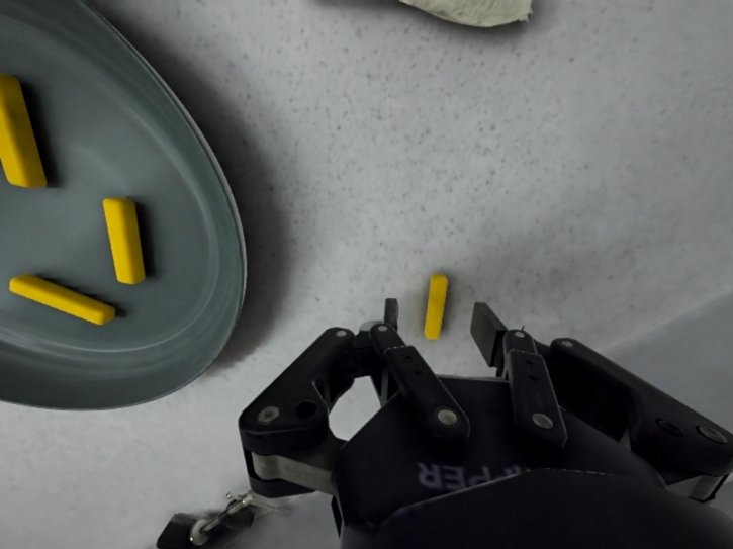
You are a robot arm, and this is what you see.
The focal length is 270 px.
[request] how far left right up down to get on the black clamp at (226, 528)
Answer in cm.
[reply] Approximately 20.1 centimeters to the left and 26.5 centimeters down.
[request] What is the depth gap between the gripper fingertips and the yellow stick at (436, 310), along the approach direction only? Answer in cm.
[reply] The yellow stick at (436, 310): 2.8 centimeters.
[request] How close are the fingertips to the surface at (198, 349), distance-wise? Answer in cm.
[reply] 17.1 centimeters.
[request] Which horizontal and vertical shift centers the end effector on the surface at (457, 60)? Answer in cm.
[reply] Shift 0.9 centimeters to the right and 13.9 centimeters up.
[request] how far do the fingers have to go forward to get to the black clamp at (226, 528)
Answer in cm.
[reply] 2.1 centimeters along the approach axis.
[request] If the end effector travels 7 centimeters straight along where it's pointed, does it stop short of the surface at (457, 60)?
[reply] No
